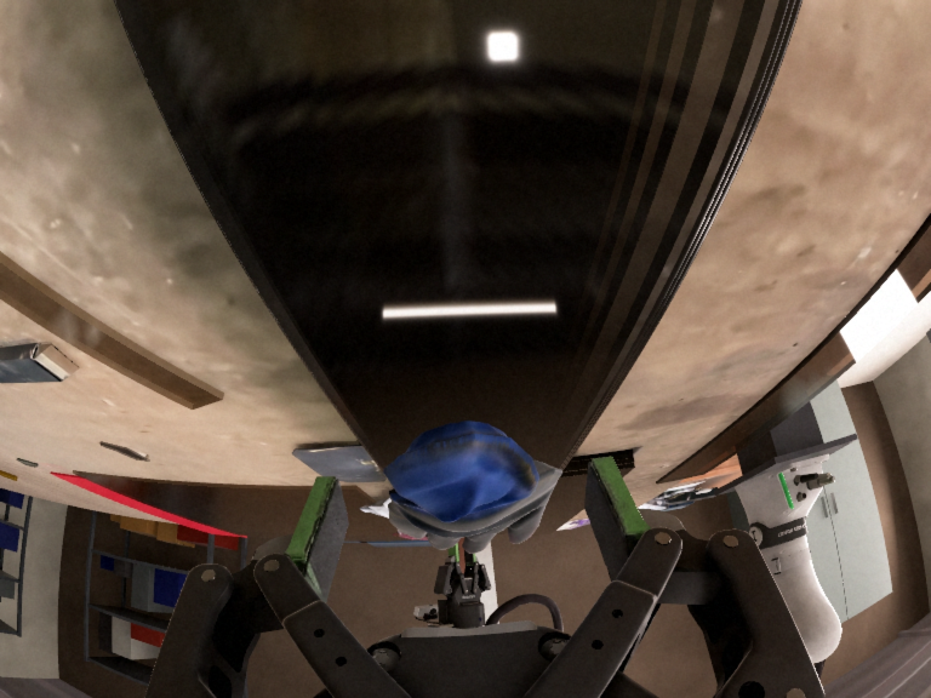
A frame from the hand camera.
fingertip-to-point (778, 296) lateral offset (metres; use signs: + is right) = 0.178
the dark profile bar located at (49, 362) left-right offset from the fingertips (metres; use signs: + is right) = -0.272
lateral correction for the long brown strip located at (858, 341) = right
point (232, 345) side relative to gripper (left/right) = left
